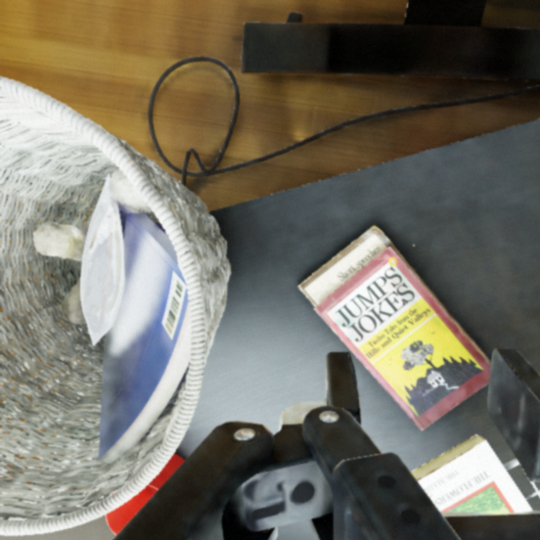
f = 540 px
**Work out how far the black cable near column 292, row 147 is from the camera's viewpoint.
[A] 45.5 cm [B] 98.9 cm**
B

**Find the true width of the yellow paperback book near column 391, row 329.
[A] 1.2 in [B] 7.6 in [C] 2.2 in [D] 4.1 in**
D

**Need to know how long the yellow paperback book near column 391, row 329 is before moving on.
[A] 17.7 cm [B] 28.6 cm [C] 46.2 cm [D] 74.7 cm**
A

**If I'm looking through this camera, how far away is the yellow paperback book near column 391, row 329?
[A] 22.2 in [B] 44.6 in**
A

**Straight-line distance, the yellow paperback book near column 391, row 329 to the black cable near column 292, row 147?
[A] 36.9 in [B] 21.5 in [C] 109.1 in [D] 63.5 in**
B

